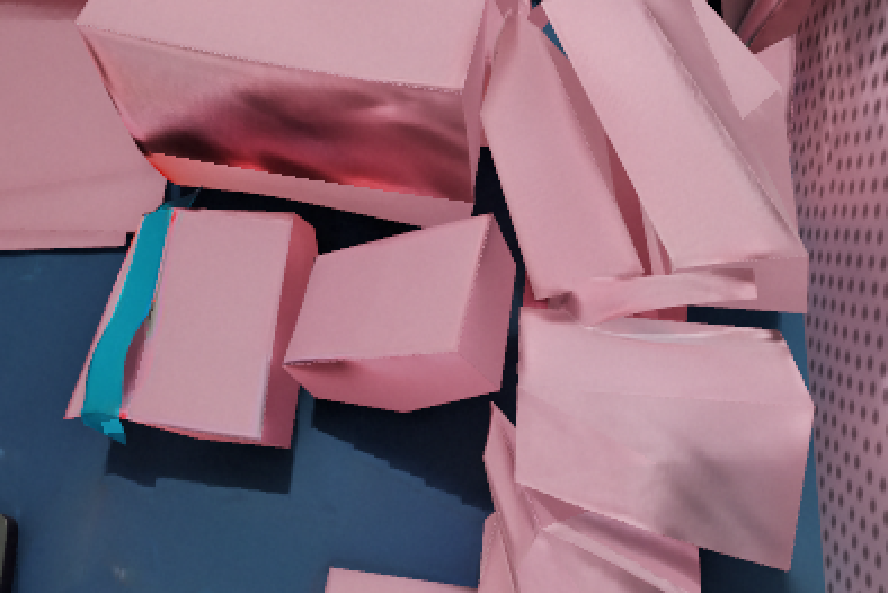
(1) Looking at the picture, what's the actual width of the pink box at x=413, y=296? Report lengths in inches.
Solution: I'd estimate 4.0 inches.
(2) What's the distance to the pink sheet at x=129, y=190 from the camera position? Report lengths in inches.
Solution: That's 17.0 inches.
